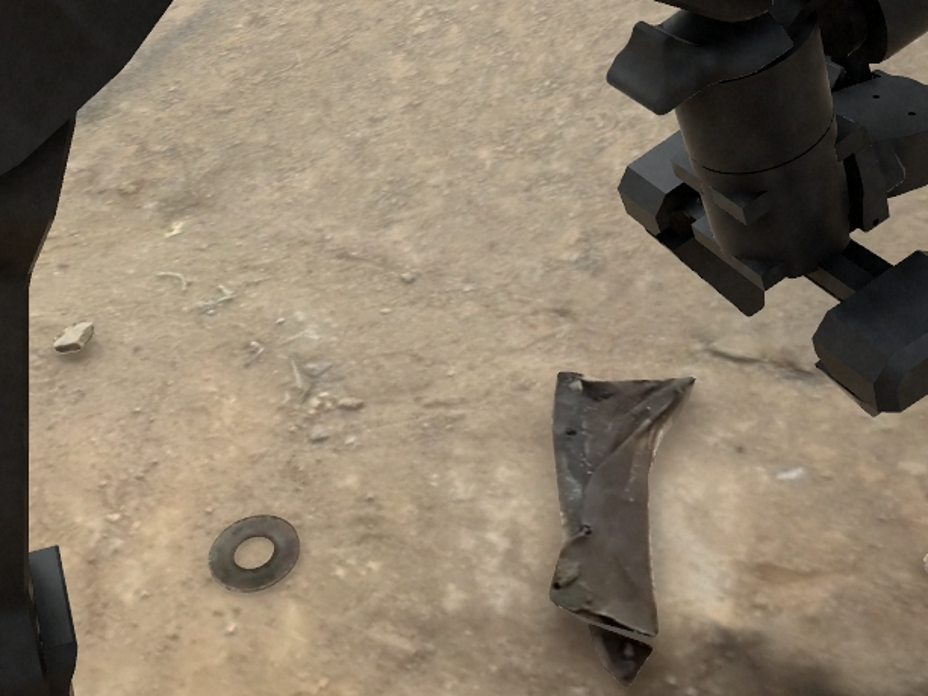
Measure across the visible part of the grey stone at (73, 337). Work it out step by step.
Physical size ≈ 3.5 cm
Opposite edges: (56, 350), (92, 325)
Size in pixels = √((92 − 56)² + (350 − 325)²) = 44 px
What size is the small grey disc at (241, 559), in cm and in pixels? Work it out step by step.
Physical size ≈ 5.6 cm
Opposite edges: (211, 574), (296, 532)
Size in pixels = √((296 − 211)² + (574 − 532)²) = 95 px
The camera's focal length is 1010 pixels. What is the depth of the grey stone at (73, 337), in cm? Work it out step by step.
Depth = focal length × physical size ÷ size in pixels = 1010 × 3.5 ÷ 44 = 80.3 cm
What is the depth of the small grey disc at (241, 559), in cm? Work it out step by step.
Depth = focal length × physical size ÷ size in pixels = 1010 × 5.6 ÷ 95 = 59.5 cm
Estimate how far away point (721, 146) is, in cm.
39.3
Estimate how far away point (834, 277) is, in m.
0.42
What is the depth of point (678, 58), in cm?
36.4
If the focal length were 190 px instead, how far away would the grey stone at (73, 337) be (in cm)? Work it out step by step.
Depth = focal length × physical size ÷ size in pixels = 190 × 3.5 ÷ 44 = 15.1 cm
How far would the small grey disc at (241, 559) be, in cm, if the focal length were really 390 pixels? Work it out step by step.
Depth = focal length × physical size ÷ size in pixels = 390 × 5.6 ÷ 95 = 23.0 cm
